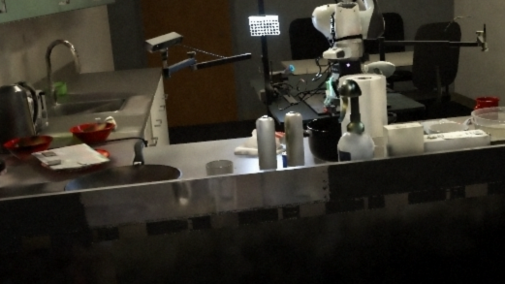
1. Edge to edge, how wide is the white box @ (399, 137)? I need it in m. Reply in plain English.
Somewhere near 0.11 m.
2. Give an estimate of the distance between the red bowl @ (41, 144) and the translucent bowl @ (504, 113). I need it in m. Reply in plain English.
1.67 m
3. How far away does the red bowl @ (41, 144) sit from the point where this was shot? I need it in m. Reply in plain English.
That's 2.22 m.
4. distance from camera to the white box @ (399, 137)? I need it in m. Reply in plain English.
It's 1.66 m away.
